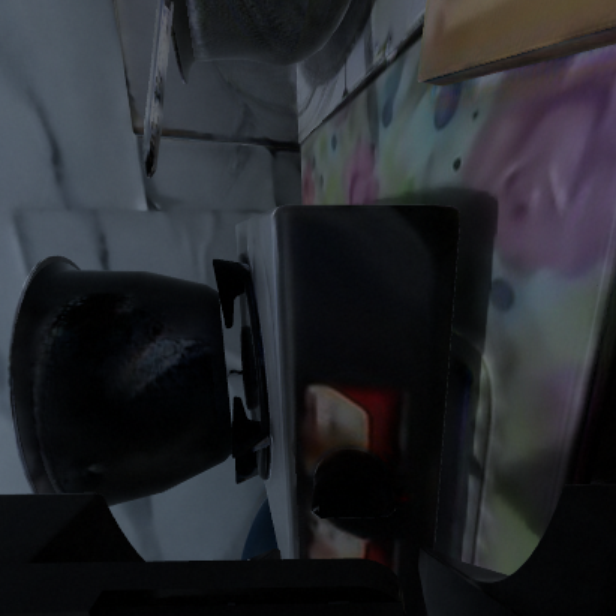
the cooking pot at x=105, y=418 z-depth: 25.0 centimetres
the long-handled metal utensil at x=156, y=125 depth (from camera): 23.1 centimetres
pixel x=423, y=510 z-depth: 17.4 centimetres
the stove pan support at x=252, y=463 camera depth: 37.1 centimetres
